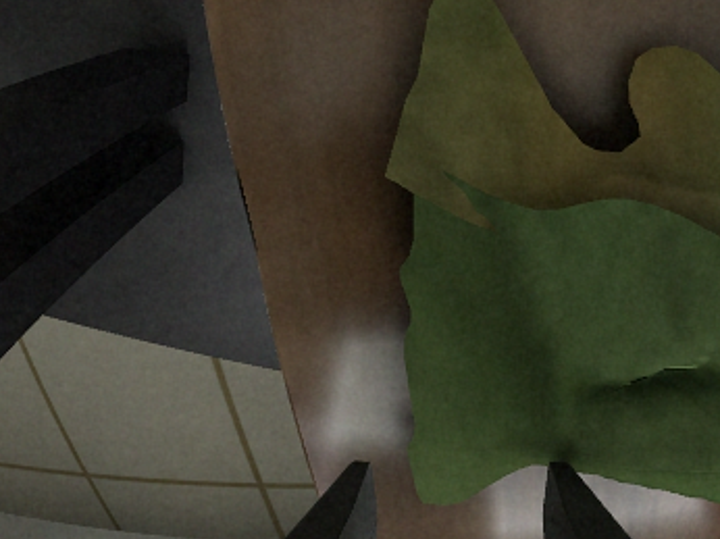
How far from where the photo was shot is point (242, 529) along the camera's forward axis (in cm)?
131.4

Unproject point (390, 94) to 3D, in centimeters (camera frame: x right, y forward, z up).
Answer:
(0.4, 9.1, 2.7)

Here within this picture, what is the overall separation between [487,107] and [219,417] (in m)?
1.154

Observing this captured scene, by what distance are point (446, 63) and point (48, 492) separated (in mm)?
1645

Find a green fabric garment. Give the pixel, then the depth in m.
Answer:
(592, 302), 0.076 m

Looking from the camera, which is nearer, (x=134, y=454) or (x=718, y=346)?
(x=718, y=346)

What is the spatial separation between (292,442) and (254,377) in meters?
0.162

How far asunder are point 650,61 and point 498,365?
0.051m

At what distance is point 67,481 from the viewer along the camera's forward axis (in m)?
1.339

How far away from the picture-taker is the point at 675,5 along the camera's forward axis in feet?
0.254

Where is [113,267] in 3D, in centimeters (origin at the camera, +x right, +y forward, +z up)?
(-31.3, 73.7, 0.0)

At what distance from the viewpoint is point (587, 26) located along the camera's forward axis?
0.081 metres

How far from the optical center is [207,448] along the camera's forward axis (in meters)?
1.201

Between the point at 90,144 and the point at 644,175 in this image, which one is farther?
the point at 90,144

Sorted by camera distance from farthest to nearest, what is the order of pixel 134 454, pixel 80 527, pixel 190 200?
pixel 80 527
pixel 134 454
pixel 190 200

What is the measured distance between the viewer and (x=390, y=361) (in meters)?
0.113

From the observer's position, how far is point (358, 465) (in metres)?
0.095

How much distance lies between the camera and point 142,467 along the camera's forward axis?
4.139 ft
